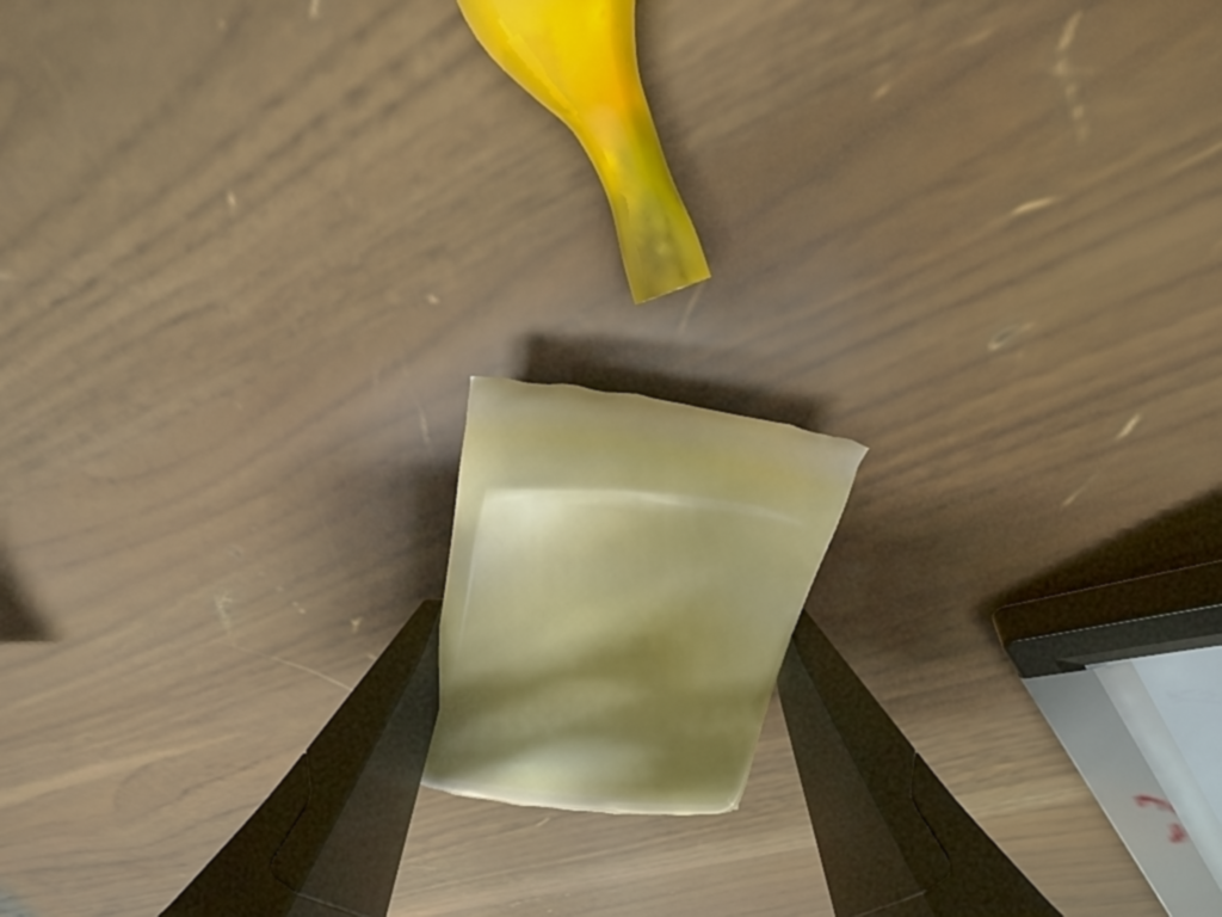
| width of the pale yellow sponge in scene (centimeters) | 6.8 |
